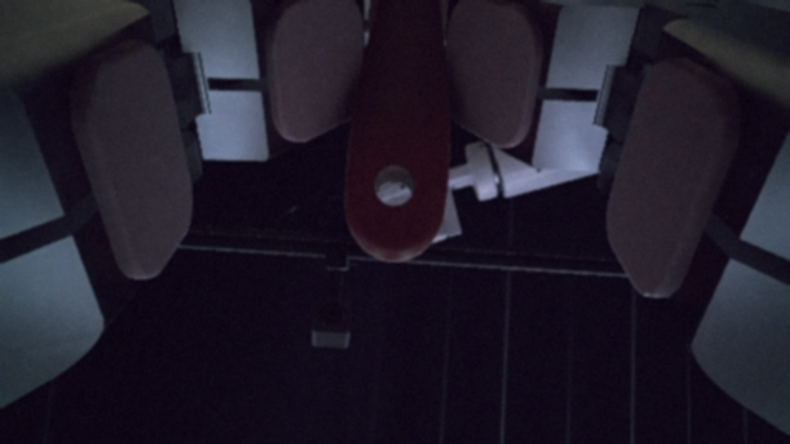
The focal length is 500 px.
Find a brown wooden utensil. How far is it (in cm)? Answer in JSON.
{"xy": [391, 67], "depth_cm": 12.2}
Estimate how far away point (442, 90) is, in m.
0.12
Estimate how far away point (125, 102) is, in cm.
6.1
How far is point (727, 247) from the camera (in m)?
0.06
